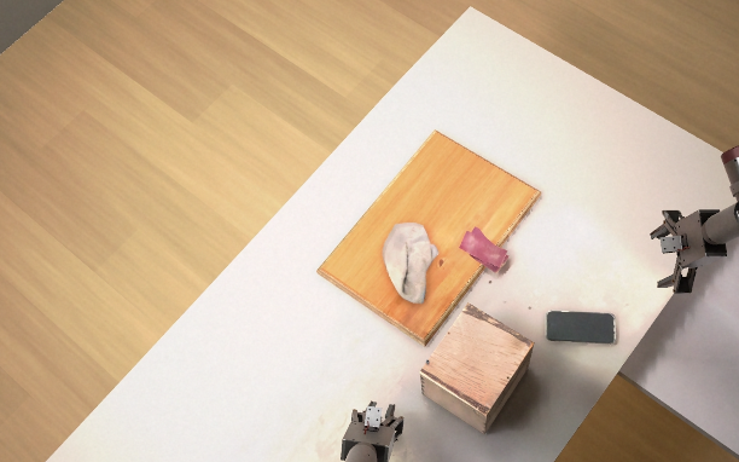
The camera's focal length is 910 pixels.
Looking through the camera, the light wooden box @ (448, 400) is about 5.8 ft away.
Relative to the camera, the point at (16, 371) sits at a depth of 8.7 ft.
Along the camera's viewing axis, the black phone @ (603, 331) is 6.1 ft out.
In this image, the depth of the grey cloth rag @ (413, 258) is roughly 6.4 ft.
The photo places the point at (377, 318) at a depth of 6.3 ft.
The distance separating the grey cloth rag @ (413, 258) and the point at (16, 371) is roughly 4.5 ft.
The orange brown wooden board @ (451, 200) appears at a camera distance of 6.6 ft.
